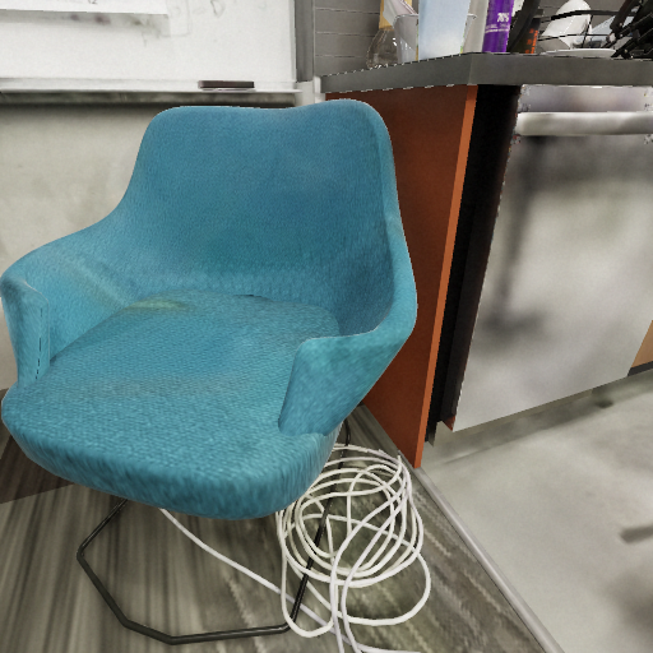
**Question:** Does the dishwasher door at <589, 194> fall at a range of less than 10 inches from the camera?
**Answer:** no

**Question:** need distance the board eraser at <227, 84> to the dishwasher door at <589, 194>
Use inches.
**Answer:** 35.8 inches or so.

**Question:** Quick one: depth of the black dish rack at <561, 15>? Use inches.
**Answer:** Approximately 38.5 inches.

